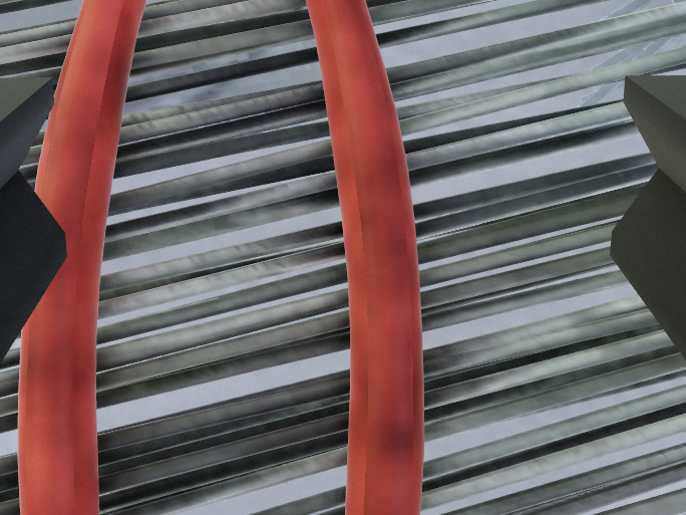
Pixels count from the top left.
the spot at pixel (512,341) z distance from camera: 7.6 inches
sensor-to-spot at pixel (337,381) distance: 7.5 inches
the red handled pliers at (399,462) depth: 6.8 inches
